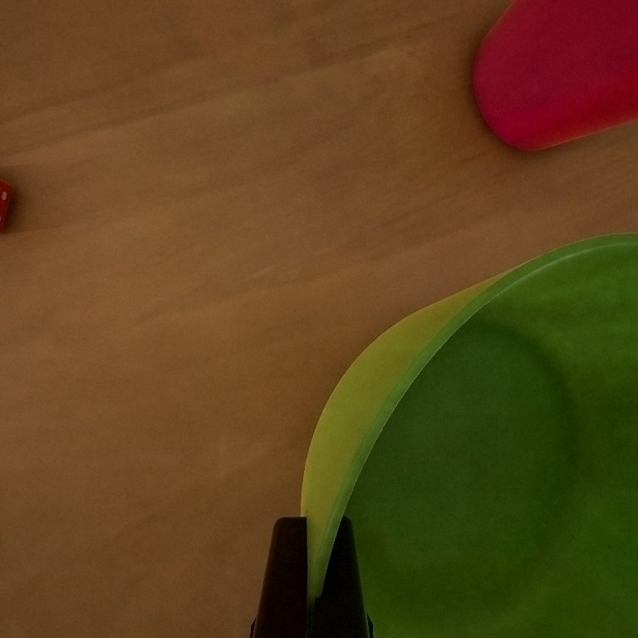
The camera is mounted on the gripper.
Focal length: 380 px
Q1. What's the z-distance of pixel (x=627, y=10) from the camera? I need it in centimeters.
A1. About 9.9 cm

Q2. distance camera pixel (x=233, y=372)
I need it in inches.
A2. About 5.3 in

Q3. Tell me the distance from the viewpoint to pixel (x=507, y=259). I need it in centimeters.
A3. About 16.7 cm

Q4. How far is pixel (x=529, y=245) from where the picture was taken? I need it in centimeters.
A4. About 17.0 cm

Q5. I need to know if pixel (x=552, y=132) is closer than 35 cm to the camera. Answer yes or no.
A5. Yes

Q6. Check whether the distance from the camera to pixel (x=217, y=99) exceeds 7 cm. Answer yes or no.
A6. Yes

